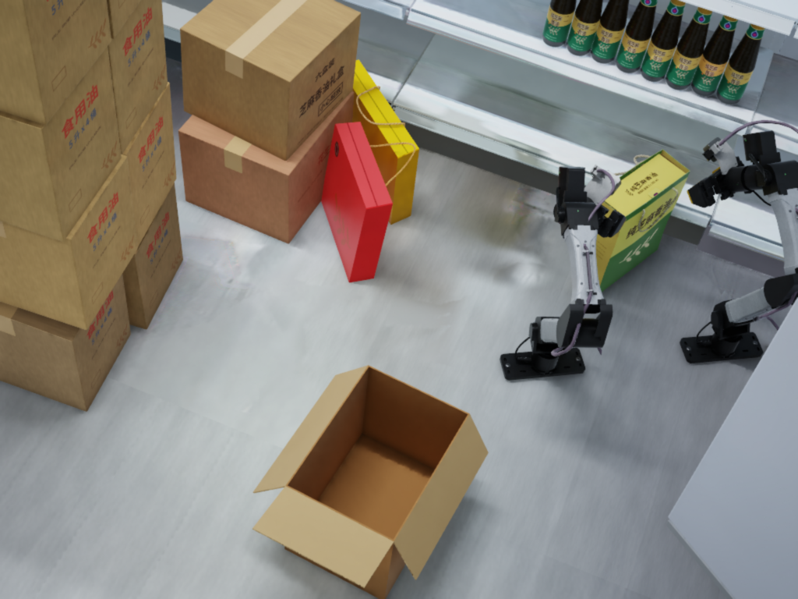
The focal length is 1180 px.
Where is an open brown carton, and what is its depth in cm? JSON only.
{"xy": [354, 465], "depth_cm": 261.8}
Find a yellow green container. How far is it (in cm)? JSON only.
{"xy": [638, 230], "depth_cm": 287.3}
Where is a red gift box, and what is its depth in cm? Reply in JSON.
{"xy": [354, 215], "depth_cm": 283.6}
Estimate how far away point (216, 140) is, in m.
2.841
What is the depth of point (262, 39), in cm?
269.3
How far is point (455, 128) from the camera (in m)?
3.155
